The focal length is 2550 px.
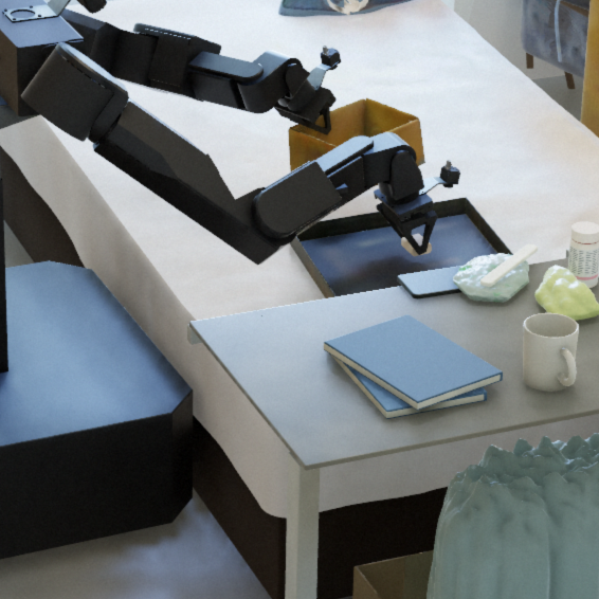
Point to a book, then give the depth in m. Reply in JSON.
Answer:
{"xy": [416, 358], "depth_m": 3.521}

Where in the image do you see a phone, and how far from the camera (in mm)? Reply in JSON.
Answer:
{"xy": [416, 284], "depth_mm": 3772}

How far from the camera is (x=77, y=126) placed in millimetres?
3894

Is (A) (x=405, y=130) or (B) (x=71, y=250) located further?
(B) (x=71, y=250)

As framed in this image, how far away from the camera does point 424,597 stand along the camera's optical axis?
12.364 feet

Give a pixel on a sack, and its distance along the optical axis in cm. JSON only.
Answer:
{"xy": [567, 543], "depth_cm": 356.0}

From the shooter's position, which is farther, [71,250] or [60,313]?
[71,250]

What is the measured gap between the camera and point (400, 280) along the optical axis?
148.95 inches

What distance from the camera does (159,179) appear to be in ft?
12.937

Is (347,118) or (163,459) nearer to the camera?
(163,459)

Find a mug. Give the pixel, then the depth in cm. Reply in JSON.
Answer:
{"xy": [559, 354], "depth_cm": 347.2}

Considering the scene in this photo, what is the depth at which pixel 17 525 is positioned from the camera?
13.474ft

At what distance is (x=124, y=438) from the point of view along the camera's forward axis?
412.1cm

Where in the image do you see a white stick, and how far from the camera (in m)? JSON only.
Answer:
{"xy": [508, 267], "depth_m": 3.789}

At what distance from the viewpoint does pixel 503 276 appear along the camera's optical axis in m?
3.770

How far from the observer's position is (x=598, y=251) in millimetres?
3768

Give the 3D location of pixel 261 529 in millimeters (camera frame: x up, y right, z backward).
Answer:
(-368, -60, -4082)

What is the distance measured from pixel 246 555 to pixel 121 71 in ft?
2.947

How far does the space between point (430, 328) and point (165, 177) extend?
0.562 meters

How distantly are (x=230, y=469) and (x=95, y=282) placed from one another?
543 mm

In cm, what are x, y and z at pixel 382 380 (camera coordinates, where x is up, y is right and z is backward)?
(-11.0, 11.3, -346.5)

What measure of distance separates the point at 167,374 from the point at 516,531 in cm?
91.0
